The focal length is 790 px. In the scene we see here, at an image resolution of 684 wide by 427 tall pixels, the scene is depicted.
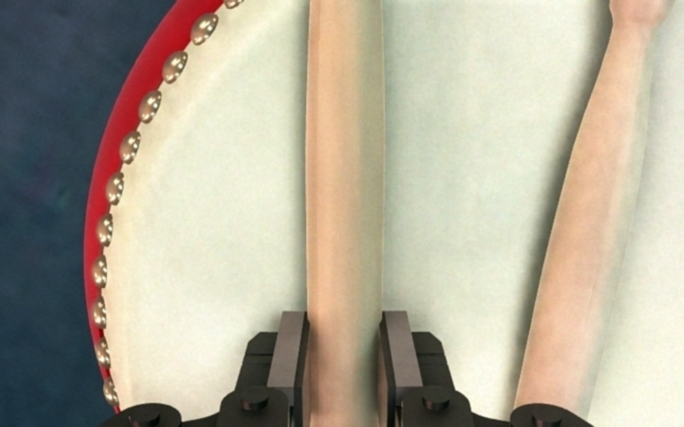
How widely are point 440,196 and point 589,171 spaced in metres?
0.03

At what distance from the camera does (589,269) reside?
0.16 metres

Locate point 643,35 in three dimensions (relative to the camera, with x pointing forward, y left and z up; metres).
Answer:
(0.153, -0.058, 0.035)

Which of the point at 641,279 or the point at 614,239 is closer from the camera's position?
the point at 614,239

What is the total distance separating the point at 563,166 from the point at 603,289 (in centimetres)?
2.9

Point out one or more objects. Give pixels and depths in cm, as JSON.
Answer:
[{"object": "wooden drumstick", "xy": [587, 274], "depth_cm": 16.5}]

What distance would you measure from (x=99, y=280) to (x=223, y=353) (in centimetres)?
3.7

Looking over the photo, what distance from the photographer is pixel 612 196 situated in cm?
16.0

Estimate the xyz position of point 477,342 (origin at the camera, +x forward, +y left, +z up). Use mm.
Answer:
(189, -32, -31)

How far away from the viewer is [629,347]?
0.622 ft

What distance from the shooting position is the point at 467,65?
0.17 m

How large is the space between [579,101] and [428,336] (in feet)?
0.20

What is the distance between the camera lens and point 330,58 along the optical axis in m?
0.15

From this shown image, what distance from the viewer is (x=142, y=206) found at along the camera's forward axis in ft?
0.59

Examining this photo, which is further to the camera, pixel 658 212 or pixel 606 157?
pixel 658 212

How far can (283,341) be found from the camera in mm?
164

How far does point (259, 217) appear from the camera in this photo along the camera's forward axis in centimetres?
17.9
